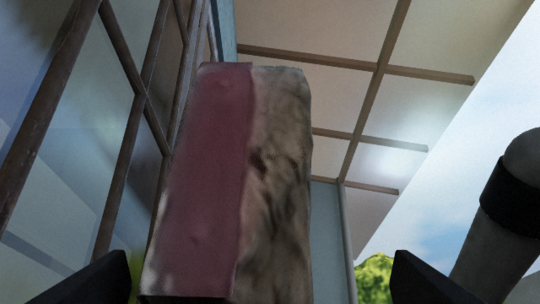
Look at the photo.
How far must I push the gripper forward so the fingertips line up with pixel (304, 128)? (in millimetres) ~31 mm
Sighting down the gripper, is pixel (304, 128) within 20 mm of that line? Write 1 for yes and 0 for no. 0
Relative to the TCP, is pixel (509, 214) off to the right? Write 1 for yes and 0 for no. 1
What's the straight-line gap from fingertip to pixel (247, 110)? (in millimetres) ~53 mm
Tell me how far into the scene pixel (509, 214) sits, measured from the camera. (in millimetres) ~395 mm
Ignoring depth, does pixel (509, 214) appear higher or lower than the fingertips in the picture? higher
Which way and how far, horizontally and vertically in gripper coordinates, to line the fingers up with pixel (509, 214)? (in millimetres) right: 266 mm, down: 162 mm
